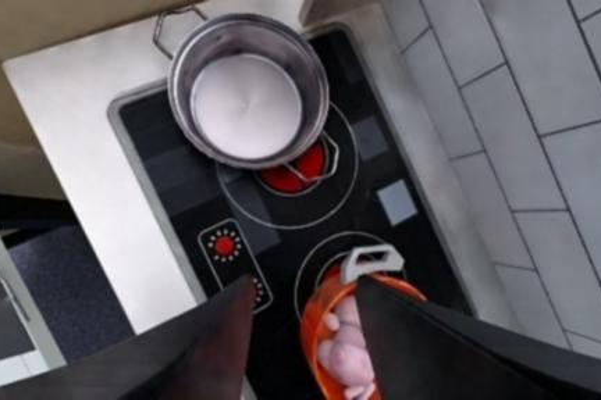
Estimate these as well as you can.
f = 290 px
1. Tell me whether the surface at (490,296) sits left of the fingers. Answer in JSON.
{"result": false}
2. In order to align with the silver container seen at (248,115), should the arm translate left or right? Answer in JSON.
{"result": "left"}
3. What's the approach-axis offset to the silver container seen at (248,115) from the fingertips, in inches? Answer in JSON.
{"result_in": 5.2}
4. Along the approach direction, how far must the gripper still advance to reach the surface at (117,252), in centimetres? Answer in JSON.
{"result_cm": 6.3}
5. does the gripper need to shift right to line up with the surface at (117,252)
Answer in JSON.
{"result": false}
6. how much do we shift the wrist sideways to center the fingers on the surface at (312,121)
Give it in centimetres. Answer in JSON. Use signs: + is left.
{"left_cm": -1.1}
